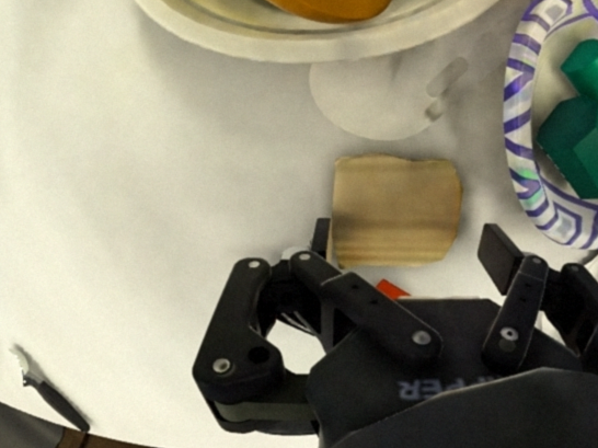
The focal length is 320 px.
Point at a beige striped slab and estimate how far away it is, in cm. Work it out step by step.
Location: (382, 203)
Edge pixels: (332, 210), (459, 210)
Size in pixels = 459 - 332 = 127 px
Actual size ~ 6.8 cm
Depth = focal length * actual size / size in pixels = 320 * 6.8 / 127 = 17.1 cm
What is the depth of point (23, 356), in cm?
27.4
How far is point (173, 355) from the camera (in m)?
0.236
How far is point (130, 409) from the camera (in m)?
0.298
